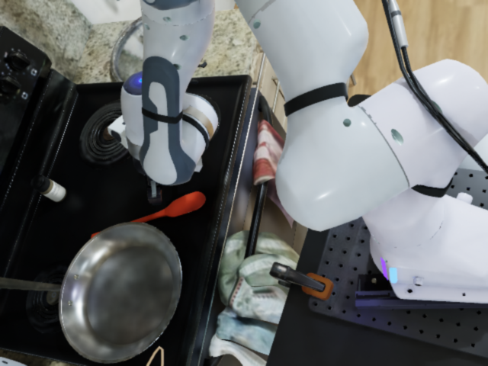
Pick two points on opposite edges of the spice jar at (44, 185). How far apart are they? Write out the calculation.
Actual size ≈ 9.7 cm
Endpoints: (32, 178), (64, 197)
Apparent size = √((64 - 32)² + (197 - 178)²) = 37 px
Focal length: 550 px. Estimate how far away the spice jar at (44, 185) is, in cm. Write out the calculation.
Distance = focal length × actual size / apparent size = 550 × 9.7 / 37 = 144.2 cm
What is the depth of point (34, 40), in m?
1.578
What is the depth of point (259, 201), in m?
1.307
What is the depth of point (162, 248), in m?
1.252
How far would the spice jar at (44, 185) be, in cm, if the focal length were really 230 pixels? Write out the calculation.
Distance = focal length × actual size / apparent size = 230 × 9.7 / 37 = 60.3 cm
